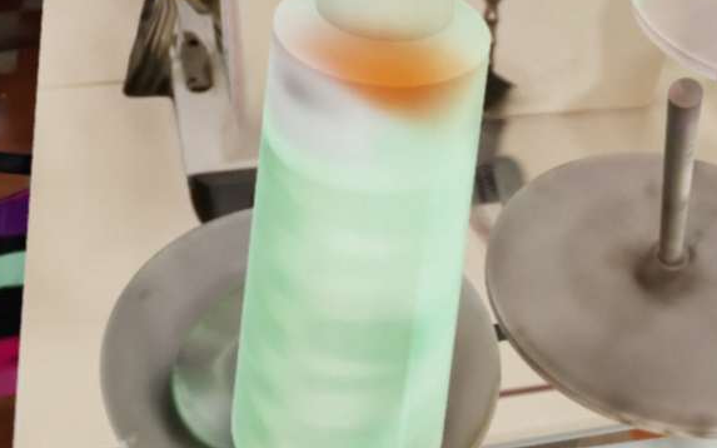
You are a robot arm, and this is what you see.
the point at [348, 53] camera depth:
15.0 centimetres.
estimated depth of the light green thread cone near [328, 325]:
18.1 centimetres.
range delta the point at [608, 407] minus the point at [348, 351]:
6.4 centimetres.
